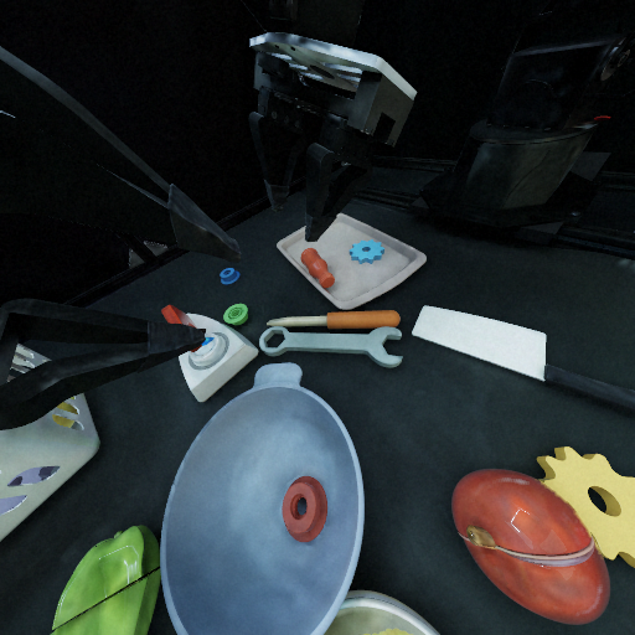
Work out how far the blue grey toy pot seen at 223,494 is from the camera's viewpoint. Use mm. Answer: 147 mm
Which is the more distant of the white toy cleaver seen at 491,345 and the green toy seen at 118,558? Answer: The white toy cleaver
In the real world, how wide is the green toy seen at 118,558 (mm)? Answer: 27 mm
